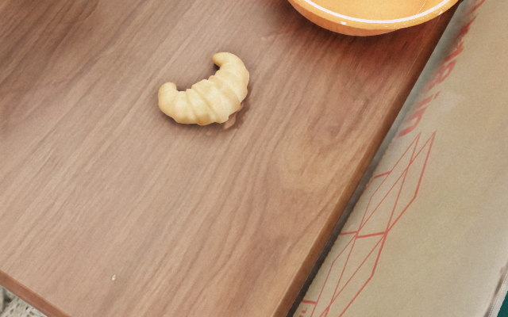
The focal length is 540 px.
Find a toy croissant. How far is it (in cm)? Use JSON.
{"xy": [202, 110], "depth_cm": 34.8}
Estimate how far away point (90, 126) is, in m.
0.361
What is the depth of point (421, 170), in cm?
31.1
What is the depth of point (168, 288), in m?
0.328
